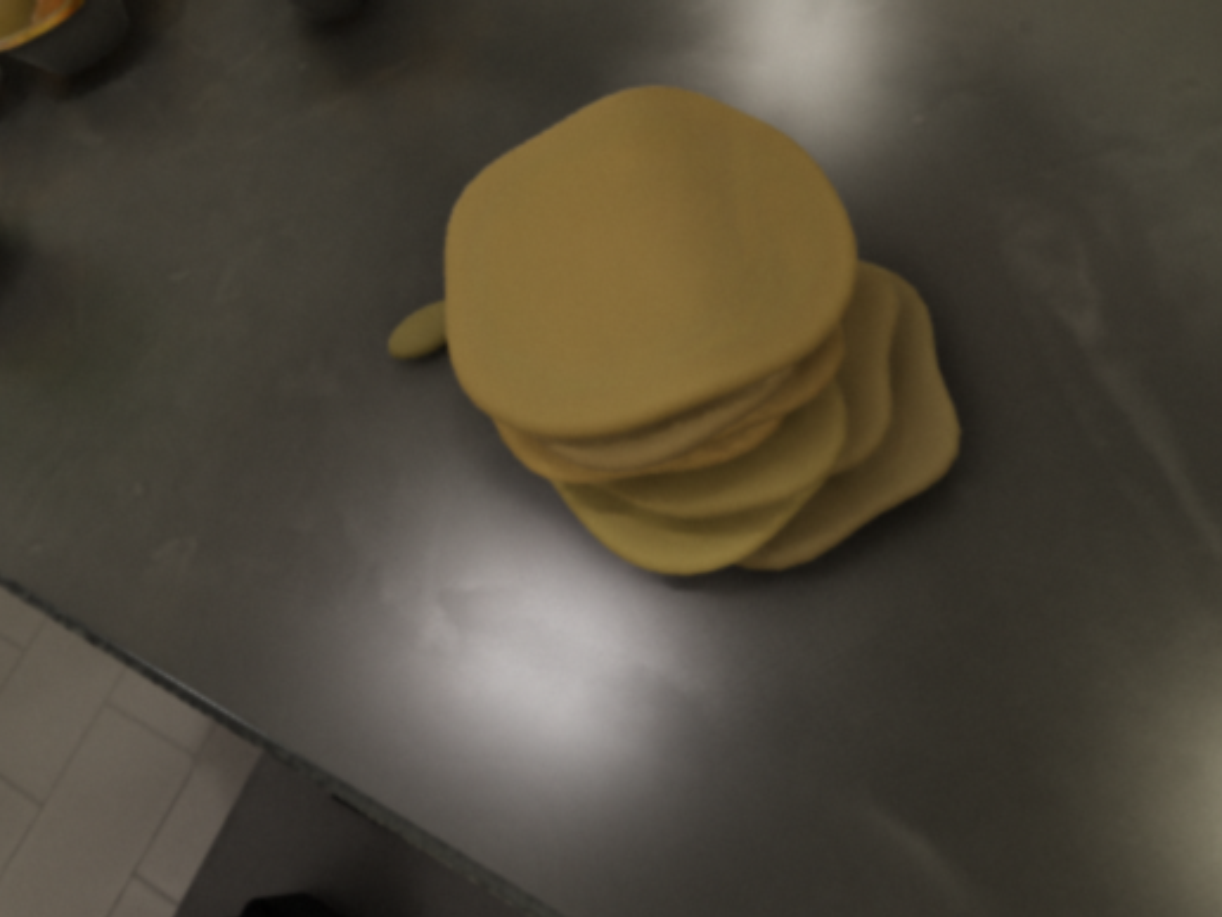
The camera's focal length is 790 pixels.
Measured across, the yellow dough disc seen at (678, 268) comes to 7.3 cm.
